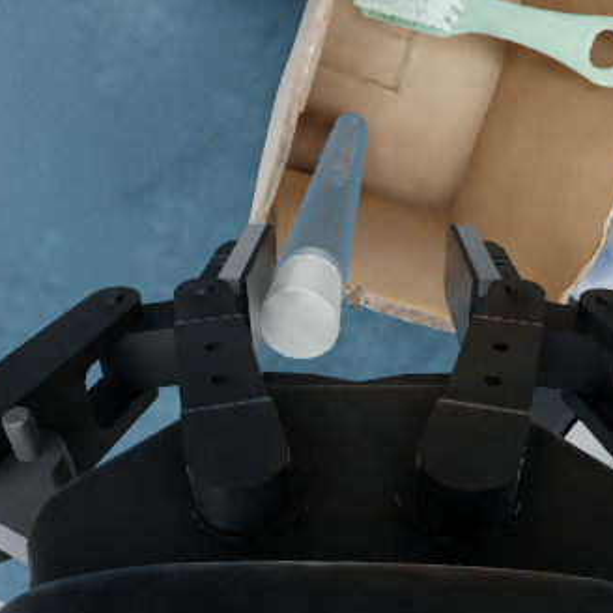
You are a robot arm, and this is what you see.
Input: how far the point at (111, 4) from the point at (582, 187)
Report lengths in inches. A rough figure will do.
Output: 11
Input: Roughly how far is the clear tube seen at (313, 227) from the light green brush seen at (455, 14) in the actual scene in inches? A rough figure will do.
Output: 6
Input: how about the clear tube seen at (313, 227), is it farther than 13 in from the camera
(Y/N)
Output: N
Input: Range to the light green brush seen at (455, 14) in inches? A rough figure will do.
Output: 9
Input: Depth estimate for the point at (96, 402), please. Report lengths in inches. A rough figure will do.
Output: 5
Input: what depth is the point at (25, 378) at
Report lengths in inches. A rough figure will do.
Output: 4
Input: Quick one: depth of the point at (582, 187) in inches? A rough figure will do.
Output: 9
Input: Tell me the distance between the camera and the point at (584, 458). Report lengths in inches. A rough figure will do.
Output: 3
